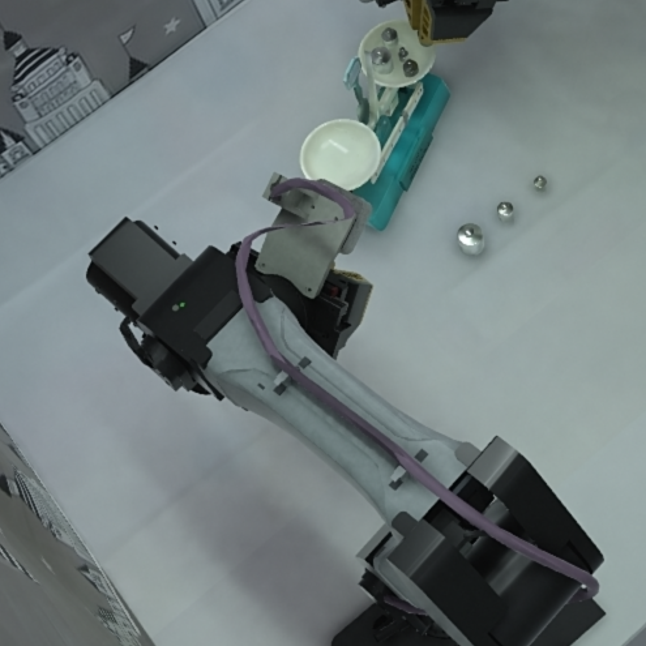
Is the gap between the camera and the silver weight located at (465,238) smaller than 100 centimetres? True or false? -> False.
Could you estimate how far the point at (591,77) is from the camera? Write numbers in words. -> One hundred thirty-six centimetres.
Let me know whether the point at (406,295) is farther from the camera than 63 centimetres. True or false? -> True.
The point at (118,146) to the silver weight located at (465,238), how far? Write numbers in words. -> Thirty-six centimetres.
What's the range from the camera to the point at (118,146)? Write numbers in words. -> One hundred forty-two centimetres.
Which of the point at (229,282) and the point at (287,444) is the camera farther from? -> The point at (287,444).
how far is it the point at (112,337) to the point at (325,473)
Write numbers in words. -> Twenty-four centimetres.
